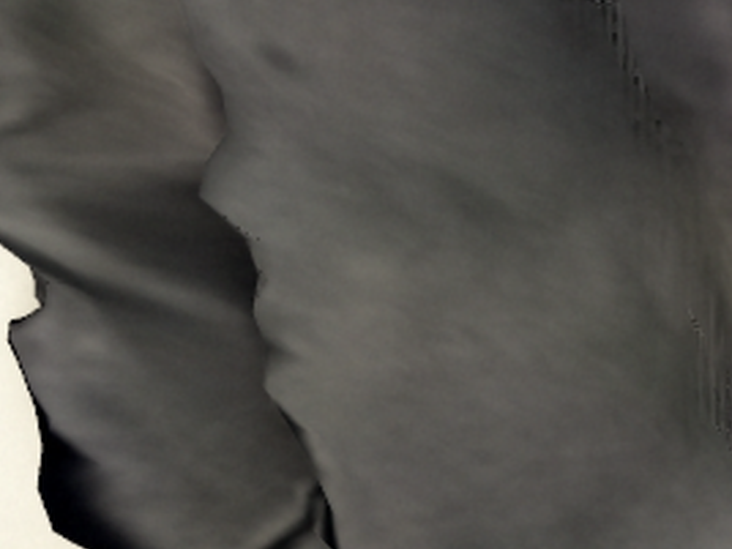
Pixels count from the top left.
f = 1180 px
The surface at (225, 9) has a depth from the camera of 28 cm.
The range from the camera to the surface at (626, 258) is 30 cm.
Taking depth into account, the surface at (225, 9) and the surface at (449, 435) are 13 cm apart.
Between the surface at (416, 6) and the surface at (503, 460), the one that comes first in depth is the surface at (416, 6).
